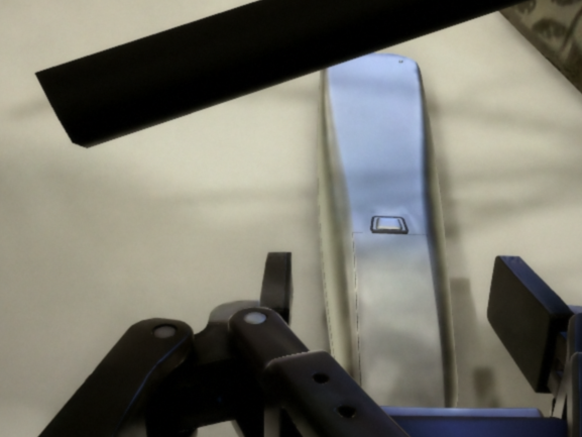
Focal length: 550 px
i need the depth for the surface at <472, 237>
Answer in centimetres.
It's 20.9 centimetres away.
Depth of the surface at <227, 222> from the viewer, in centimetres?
Around 21.3 centimetres.
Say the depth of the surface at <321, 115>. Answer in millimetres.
Roughly 227 millimetres.
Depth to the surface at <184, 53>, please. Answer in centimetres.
The depth is 4.6 centimetres.
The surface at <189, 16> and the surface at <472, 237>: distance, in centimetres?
The distance is about 17.9 centimetres.
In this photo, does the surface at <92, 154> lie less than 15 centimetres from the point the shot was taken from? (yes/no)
no
